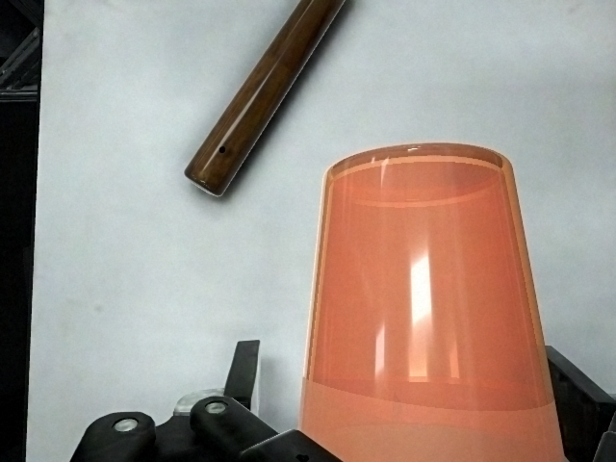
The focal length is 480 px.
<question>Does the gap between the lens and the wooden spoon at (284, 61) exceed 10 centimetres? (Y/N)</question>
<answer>Y</answer>
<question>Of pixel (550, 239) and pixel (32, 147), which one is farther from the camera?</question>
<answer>pixel (32, 147)</answer>
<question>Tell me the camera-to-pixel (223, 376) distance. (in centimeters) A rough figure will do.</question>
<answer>approx. 18 centimetres</answer>
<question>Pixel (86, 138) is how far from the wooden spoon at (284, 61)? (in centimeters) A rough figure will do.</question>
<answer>approx. 8 centimetres</answer>
